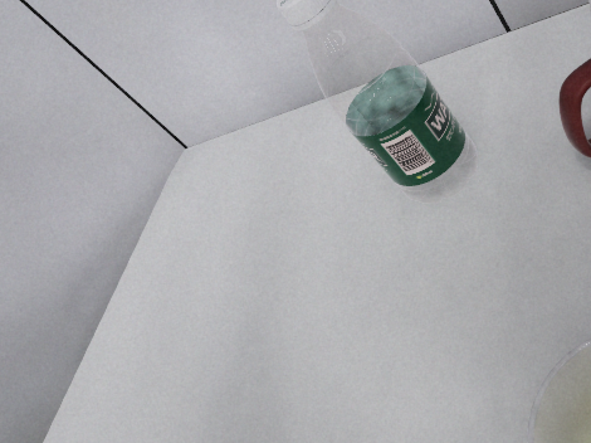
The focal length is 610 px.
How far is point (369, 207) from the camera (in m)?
0.472
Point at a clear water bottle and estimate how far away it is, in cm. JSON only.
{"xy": [355, 69], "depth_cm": 35.3}
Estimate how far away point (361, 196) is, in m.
0.484
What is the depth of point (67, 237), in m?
0.651
